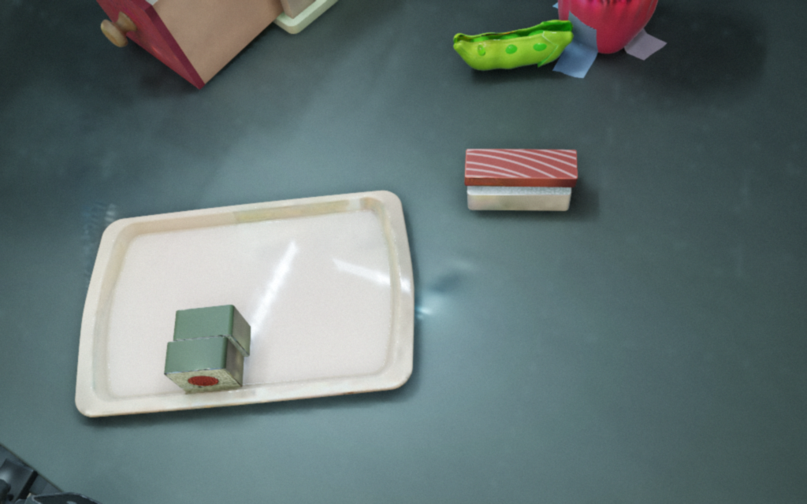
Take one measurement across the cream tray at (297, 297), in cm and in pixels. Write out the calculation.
True size ≈ 22.5 cm
Edge pixels: (82, 320), (414, 287)
Size in the image = √((414 - 82)² + (320 - 287)²) = 334 px
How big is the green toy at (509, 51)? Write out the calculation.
True size ≈ 8.0 cm
Edge pixels: (461, 57), (568, 45)
Size in the image = √((568 - 461)² + (57 - 45)²) = 108 px
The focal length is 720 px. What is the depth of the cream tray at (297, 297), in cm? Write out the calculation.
Distance from the camera = focal length · true size / size in the image = 720 · 22.5 / 334 = 48.5 cm
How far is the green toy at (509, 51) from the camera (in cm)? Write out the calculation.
Distance from the camera = focal length · true size / size in the image = 720 · 8.0 / 108 = 53.3 cm
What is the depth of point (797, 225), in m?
0.47
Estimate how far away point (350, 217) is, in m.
0.51
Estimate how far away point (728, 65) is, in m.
0.54
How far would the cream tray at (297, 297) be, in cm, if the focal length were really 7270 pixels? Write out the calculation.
Distance from the camera = focal length · true size / size in the image = 7270 · 22.5 / 334 = 489.7 cm
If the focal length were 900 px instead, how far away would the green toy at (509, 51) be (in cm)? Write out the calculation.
Distance from the camera = focal length · true size / size in the image = 900 · 8.0 / 108 = 66.7 cm
